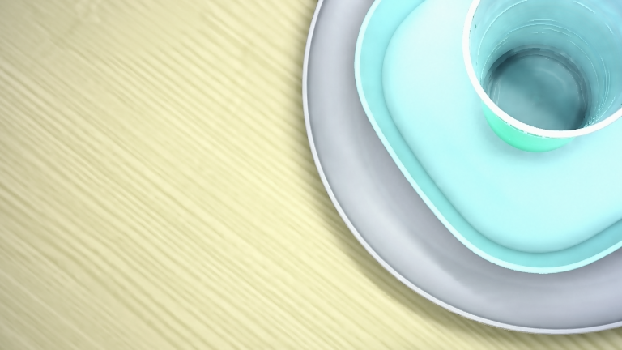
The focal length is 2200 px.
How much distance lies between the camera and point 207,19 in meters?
1.189

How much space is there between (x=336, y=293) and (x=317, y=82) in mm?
113

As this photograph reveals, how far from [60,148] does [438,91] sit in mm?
204

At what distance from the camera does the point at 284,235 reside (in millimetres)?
1165

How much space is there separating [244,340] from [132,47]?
0.170m

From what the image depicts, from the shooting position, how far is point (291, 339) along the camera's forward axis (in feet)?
3.785

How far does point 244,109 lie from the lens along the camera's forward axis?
1.179 m

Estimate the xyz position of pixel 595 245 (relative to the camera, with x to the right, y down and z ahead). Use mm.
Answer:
(147, 37, 1138)

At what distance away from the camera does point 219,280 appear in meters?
1.160

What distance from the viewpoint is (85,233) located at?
1.166m

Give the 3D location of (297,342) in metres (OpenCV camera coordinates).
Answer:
(-0.007, 0.087, 1.153)

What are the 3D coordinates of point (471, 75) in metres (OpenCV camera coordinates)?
(0.077, -0.047, 1.050)

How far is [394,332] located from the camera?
3.786 ft

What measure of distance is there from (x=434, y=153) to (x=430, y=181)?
1.7 cm

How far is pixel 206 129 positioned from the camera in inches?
46.34

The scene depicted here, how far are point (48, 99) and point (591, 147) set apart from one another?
0.291 metres

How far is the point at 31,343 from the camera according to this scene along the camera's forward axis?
1154 millimetres

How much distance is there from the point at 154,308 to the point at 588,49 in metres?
0.264
